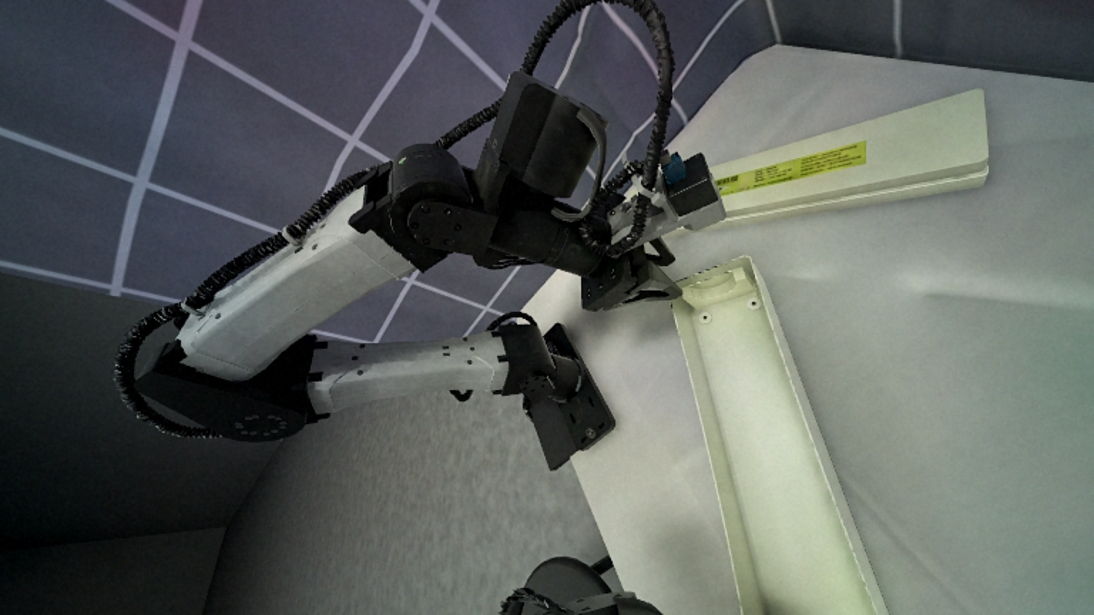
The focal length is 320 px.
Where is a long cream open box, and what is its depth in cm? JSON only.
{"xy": [774, 450], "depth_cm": 30.7}
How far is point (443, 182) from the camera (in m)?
0.20
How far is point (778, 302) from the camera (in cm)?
34.8
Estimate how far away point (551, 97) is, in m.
0.20
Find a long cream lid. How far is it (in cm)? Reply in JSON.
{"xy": [853, 155], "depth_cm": 31.3}
